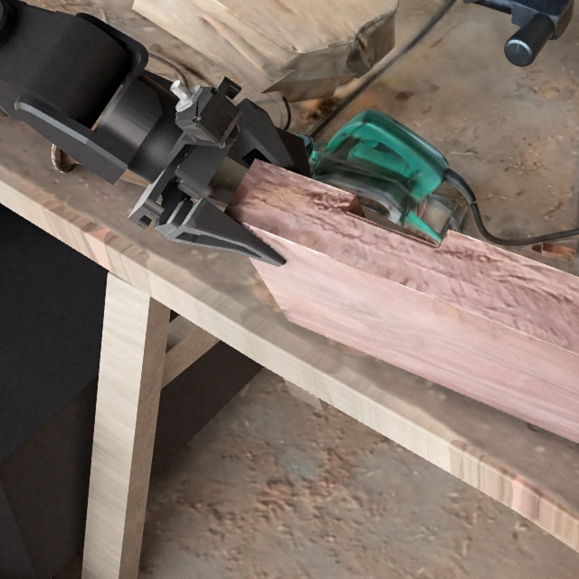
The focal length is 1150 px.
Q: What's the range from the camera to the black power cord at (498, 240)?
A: 1561 mm.
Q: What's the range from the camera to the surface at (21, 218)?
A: 1288 mm.
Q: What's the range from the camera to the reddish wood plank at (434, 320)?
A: 728 mm.
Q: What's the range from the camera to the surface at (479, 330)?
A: 702 mm.
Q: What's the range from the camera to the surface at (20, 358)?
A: 1138 mm.
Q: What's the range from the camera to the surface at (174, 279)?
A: 953 mm.
